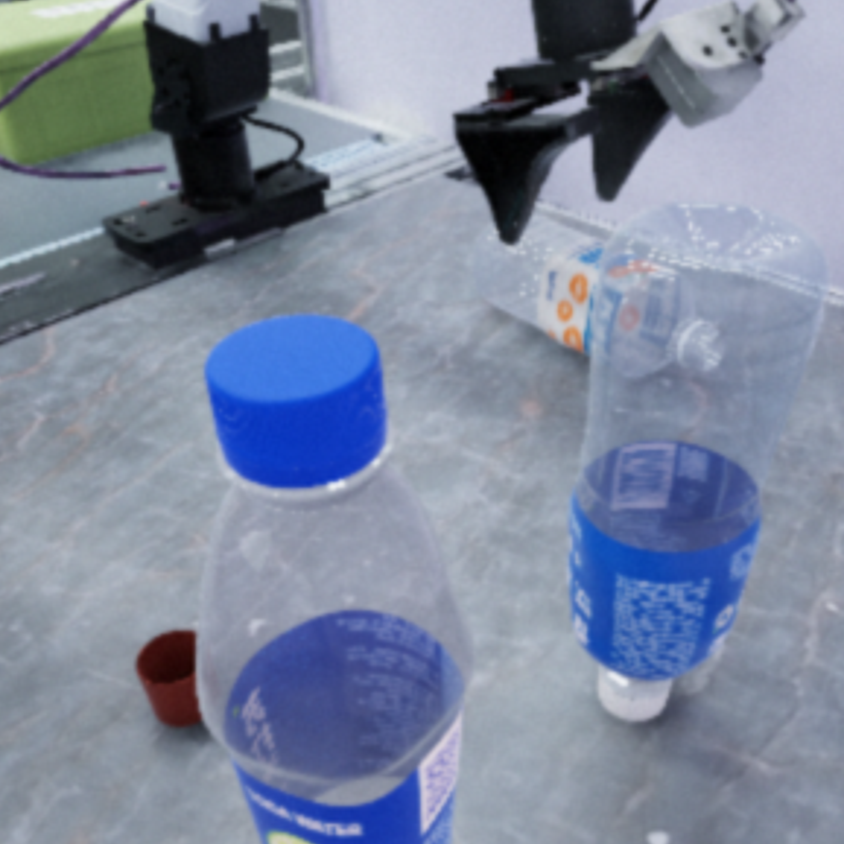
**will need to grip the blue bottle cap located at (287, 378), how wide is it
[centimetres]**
about 2.8 cm

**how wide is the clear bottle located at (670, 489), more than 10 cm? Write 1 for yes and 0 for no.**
0

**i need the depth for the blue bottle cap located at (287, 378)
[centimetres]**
about 13.8 cm

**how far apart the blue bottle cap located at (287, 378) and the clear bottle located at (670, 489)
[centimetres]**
about 15.5 cm

